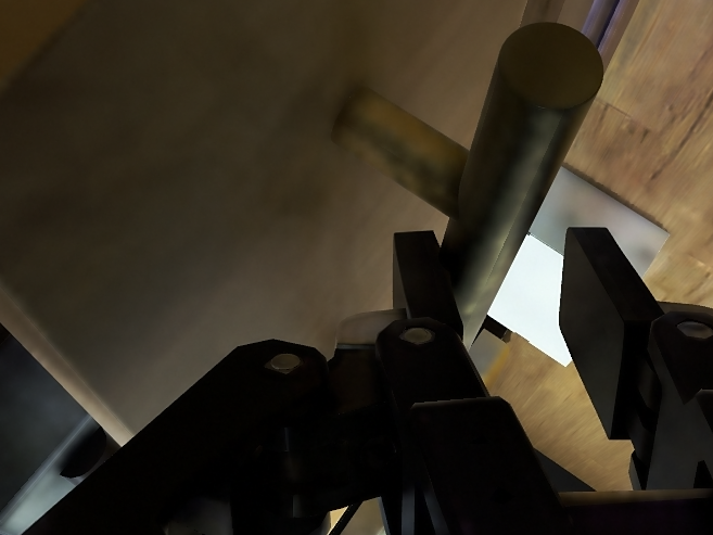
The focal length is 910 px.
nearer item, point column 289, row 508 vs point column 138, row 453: point column 138, row 453
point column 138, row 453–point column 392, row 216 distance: 4.8in
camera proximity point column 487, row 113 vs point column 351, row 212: point column 487, row 113
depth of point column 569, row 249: 6.5in
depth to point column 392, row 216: 8.5in
